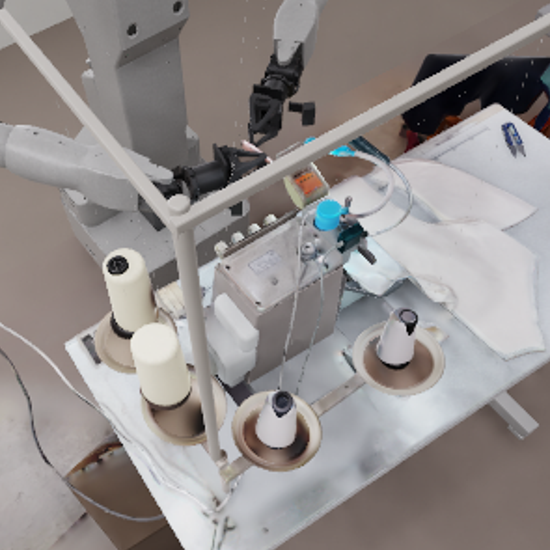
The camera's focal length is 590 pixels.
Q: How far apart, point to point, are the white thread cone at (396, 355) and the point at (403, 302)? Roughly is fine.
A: 0.3m
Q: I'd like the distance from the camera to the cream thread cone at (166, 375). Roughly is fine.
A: 0.7m
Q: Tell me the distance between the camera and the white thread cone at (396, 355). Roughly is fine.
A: 0.9m
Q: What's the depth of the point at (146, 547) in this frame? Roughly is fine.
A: 1.3m
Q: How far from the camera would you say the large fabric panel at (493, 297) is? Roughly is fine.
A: 1.2m
